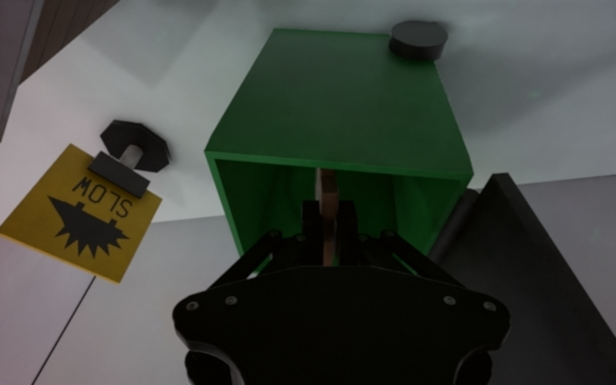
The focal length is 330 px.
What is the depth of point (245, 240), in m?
0.189
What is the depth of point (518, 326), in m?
0.107
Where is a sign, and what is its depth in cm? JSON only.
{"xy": [108, 231], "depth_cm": 25.1}
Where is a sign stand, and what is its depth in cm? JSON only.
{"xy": [144, 151], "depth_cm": 29.3}
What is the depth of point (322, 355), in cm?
7.7
